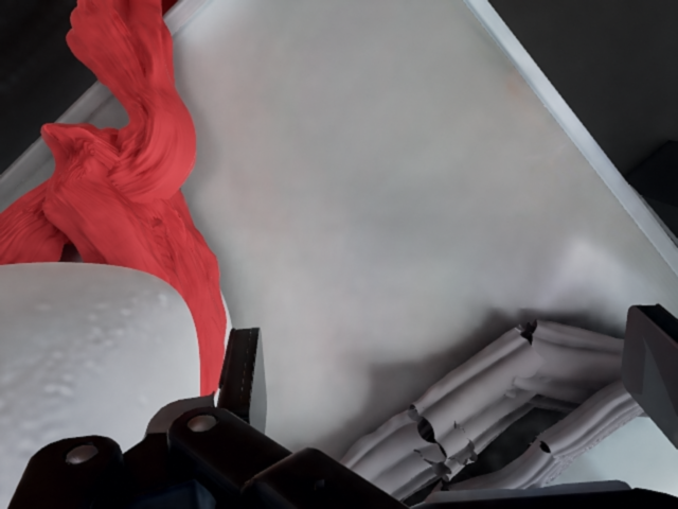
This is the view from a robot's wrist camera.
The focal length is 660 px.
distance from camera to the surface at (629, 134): 108.0 cm
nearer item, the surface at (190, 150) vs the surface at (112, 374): the surface at (112, 374)
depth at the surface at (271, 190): 36.2 cm
